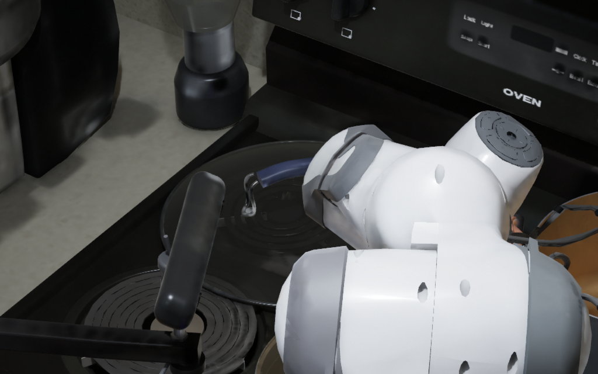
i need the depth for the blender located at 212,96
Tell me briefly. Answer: That's 2.52 metres.
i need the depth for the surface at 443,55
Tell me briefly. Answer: Depth: 2.28 metres.
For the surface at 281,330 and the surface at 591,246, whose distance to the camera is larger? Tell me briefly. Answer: The surface at 591,246.
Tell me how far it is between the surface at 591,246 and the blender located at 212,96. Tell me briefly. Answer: It's about 0.58 metres.
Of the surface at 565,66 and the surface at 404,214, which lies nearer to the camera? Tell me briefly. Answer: The surface at 404,214 is closest.
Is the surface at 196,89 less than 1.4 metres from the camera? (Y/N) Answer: N.
